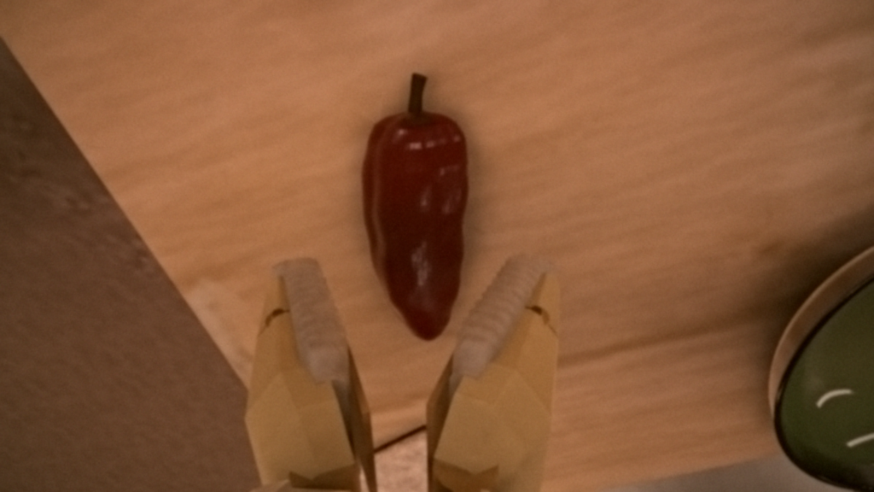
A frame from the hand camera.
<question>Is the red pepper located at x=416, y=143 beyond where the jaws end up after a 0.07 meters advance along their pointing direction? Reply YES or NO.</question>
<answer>NO</answer>
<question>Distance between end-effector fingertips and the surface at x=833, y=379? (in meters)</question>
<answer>Approx. 0.292 meters</answer>
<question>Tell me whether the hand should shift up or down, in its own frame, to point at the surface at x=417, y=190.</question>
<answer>Up</answer>
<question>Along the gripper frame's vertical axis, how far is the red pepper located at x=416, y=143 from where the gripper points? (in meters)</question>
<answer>Up 0.047 meters</answer>
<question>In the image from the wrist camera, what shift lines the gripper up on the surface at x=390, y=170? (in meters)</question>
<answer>Left 0.012 meters, up 0.035 meters</answer>
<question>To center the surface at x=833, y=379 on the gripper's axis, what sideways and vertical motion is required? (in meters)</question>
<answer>Right 0.262 meters, down 0.111 meters</answer>
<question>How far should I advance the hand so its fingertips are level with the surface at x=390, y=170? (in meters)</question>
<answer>Approx. 0.040 meters</answer>
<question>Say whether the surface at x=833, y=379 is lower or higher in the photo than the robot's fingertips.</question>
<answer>Lower</answer>
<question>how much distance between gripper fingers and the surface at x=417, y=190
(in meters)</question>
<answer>Approx. 0.046 meters</answer>
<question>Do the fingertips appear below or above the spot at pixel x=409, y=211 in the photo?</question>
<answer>Below</answer>
